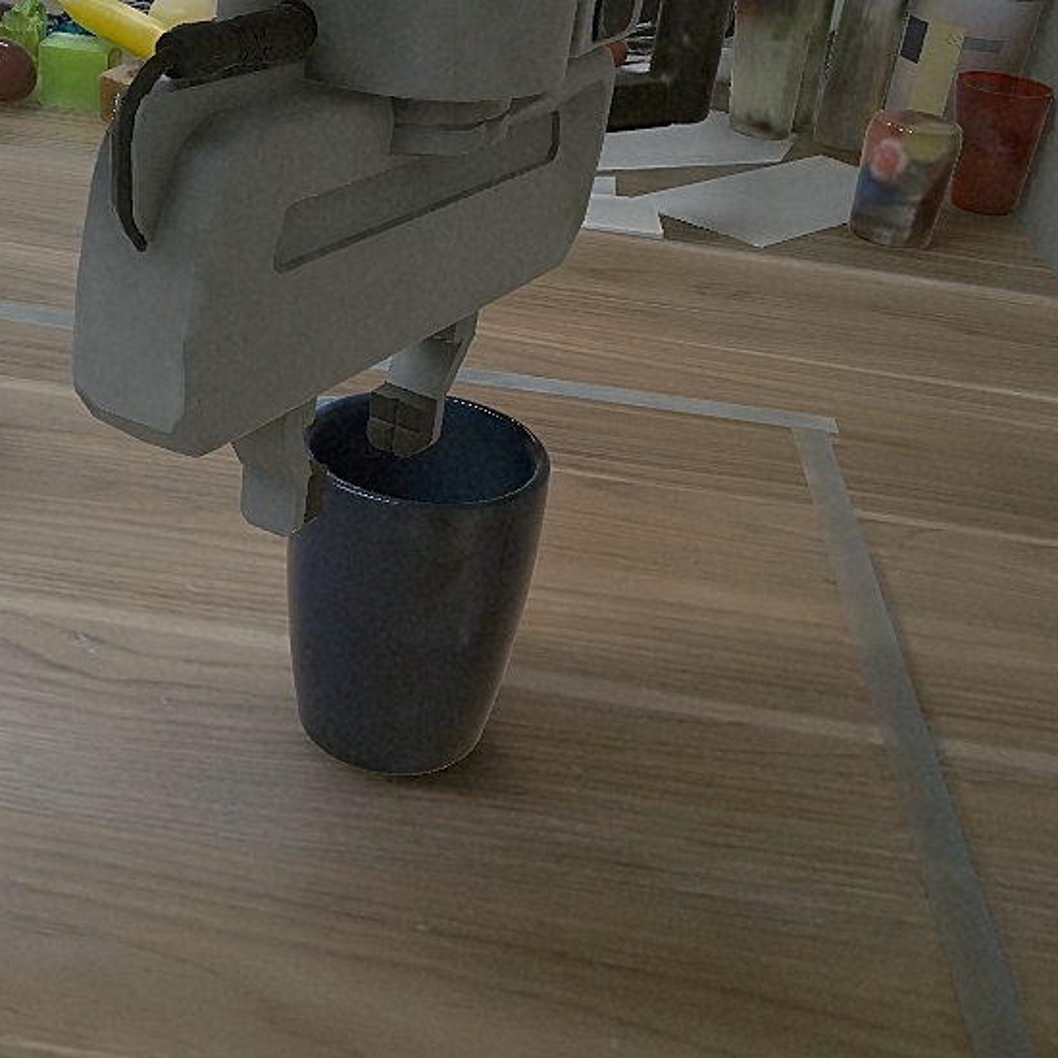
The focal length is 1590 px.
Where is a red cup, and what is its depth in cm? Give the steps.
Pixel: (989, 143)
Endpoints: (999, 215), (1004, 73)
Apparent span = sqrt((1004 - 999)^2 + (215 - 73)^2) = 142 px
Actual span ≈ 12.5 cm
Depth = focal length * actual span / apparent span = 1590 * 12.5 / 142 = 140.0 cm
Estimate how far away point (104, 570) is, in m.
0.609
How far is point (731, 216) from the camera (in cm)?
124.9
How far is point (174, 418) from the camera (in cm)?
34.6
